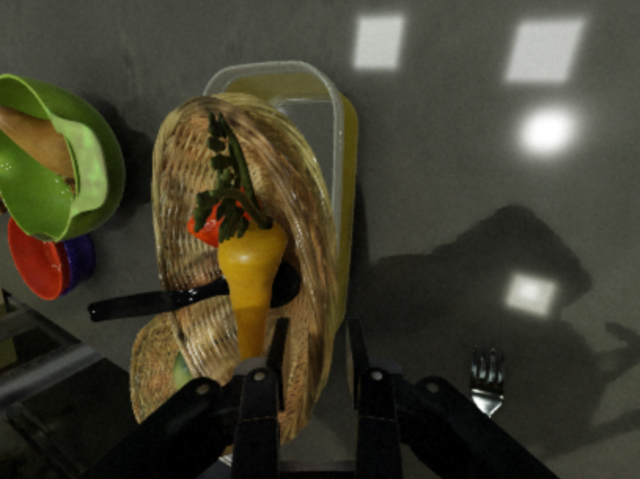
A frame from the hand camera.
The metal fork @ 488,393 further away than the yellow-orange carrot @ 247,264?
Yes

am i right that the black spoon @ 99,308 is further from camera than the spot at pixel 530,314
Yes

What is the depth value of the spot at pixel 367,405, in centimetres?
10.2

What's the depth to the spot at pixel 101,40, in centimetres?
37.4

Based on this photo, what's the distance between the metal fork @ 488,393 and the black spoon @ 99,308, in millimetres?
348

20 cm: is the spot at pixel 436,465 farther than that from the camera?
No

